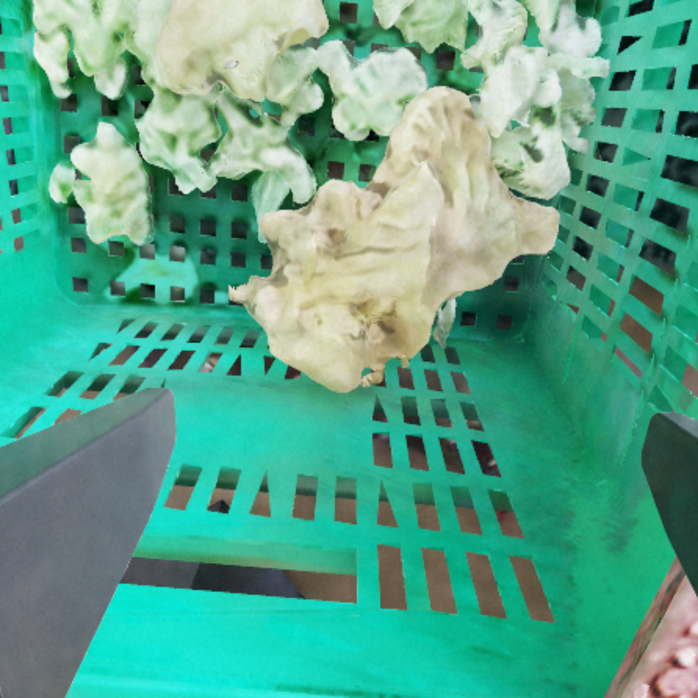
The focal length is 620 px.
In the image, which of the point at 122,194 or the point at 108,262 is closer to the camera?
the point at 122,194

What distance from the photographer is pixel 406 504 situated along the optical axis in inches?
9.86

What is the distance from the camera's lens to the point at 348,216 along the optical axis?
337mm

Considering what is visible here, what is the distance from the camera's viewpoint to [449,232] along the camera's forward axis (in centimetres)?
31.5

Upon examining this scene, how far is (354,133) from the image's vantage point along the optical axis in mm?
369

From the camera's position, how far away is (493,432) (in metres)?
0.310

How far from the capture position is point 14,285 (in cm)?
36.6

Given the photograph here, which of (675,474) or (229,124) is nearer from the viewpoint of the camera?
(675,474)

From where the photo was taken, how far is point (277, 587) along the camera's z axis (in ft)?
1.701

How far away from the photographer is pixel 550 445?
0.303 m

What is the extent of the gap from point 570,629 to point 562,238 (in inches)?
10.24

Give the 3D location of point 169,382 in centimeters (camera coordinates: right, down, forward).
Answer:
(-9.5, 1.8, 33.1)

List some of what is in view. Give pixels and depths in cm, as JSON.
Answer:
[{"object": "large cauliflower chunk", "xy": [323, 316], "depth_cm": 31.9}]

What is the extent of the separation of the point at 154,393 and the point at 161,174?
0.322m

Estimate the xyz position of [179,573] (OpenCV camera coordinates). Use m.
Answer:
(-0.123, 0.162, 0.446)

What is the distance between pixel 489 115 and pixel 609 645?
0.824 feet

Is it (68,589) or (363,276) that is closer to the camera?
(68,589)

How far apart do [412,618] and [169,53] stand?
0.893ft
